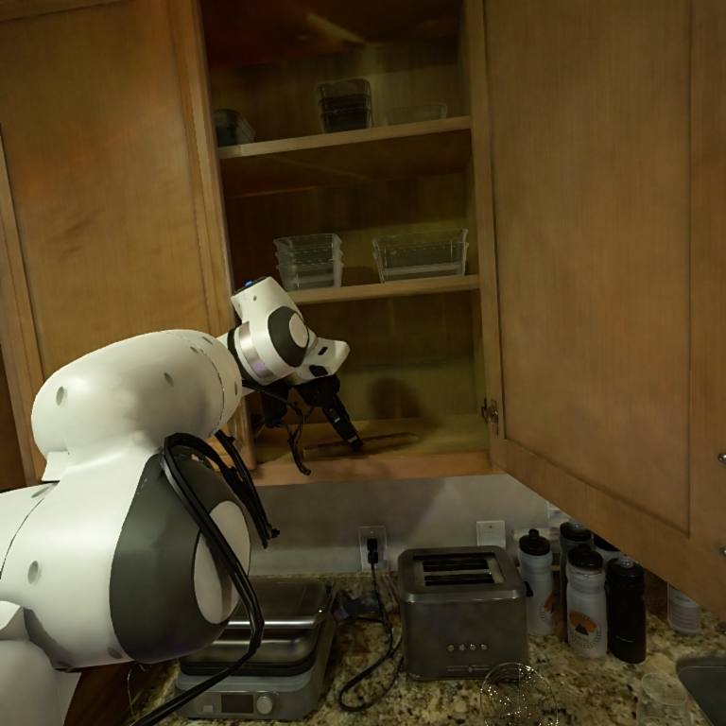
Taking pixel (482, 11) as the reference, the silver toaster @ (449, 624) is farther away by 25.1 centimeters.
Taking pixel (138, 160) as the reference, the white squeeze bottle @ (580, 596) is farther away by 17.4 centimeters.
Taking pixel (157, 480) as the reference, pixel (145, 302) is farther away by 51.4 centimeters.
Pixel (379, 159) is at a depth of 85.4 centimeters.
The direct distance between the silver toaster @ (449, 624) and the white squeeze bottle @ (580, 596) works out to 28.9 centimeters.
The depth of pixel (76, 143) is 74.8 centimeters.
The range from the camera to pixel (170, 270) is 76.2 centimeters.
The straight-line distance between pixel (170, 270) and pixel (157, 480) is 59.3 centimeters.
